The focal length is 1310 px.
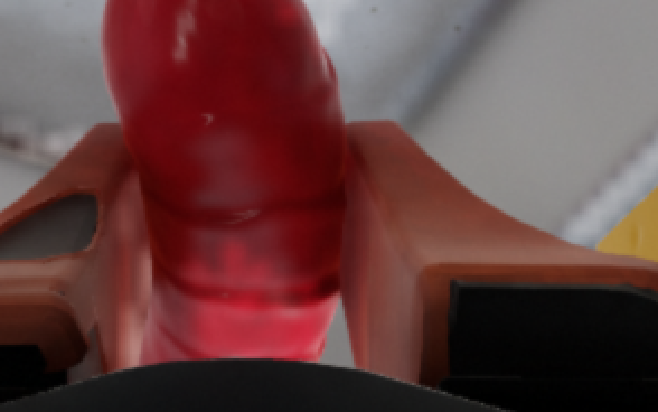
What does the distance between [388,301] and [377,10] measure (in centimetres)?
11.6

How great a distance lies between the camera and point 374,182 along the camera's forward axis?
0.15 m

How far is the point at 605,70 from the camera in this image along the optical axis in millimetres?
209

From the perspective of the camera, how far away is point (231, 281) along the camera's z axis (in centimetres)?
16.7

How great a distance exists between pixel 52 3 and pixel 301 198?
0.09 metres

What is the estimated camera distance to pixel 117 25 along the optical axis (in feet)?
0.48

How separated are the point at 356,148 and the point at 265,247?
0.02 metres

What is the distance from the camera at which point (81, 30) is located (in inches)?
9.40

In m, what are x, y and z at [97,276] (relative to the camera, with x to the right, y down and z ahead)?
(-0.023, 0.007, 0.127)

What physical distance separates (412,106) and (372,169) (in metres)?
0.11

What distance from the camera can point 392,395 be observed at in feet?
0.30

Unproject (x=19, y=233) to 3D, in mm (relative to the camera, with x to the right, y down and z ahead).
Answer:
(-32, 3, 134)

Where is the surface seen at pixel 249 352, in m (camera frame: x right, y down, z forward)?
(-0.011, 0.020, 0.179)

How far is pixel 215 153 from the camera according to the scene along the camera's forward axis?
0.15m

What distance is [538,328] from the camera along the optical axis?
0.11 m

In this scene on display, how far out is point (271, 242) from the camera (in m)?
0.16
